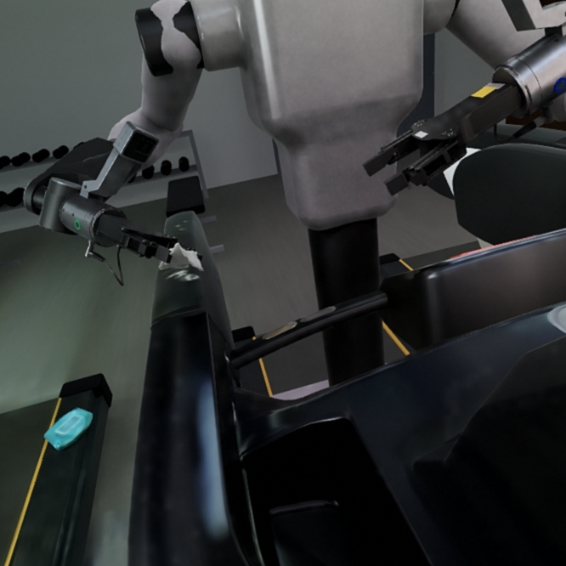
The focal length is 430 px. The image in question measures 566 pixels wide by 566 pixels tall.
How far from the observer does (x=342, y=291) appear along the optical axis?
31.27 inches

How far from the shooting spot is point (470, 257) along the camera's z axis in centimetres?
43.9

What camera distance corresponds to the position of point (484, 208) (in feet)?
3.845

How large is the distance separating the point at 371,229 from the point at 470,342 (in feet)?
1.360

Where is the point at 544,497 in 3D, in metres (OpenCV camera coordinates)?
(0.095, 0.078, 0.153)

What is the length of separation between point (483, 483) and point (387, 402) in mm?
164

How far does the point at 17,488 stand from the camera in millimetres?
1479

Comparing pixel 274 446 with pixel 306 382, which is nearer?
pixel 274 446

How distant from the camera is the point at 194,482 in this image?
1.062 ft

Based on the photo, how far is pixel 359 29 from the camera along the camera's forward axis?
1.874ft

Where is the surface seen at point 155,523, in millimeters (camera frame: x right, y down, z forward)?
(-86, 163, 289)

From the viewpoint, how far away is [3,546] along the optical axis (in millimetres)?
1290

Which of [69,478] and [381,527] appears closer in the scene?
[381,527]

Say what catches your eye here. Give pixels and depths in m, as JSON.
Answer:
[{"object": "crumpled white wipe", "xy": [177, 251], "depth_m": 0.490}, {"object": "black treadmill crossbar", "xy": [240, 356], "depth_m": 0.541}]

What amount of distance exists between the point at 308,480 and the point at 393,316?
0.737 ft

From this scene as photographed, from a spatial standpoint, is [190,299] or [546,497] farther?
[190,299]

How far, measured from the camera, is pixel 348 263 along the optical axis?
766 millimetres

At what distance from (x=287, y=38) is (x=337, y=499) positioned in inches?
21.63
